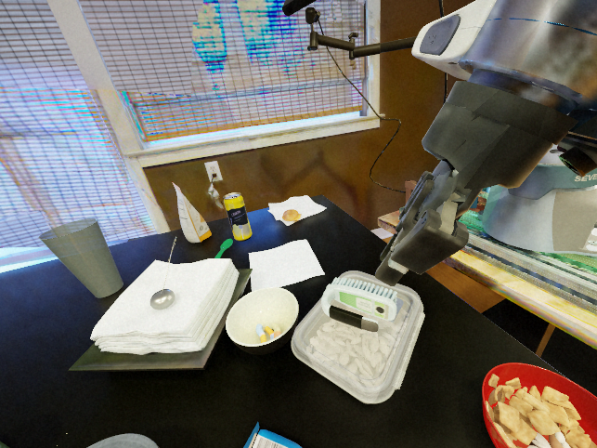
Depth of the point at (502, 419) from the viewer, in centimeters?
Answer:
22.7 cm
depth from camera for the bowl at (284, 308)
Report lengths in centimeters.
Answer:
41.6 cm
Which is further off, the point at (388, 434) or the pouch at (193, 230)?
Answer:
The pouch at (193, 230)
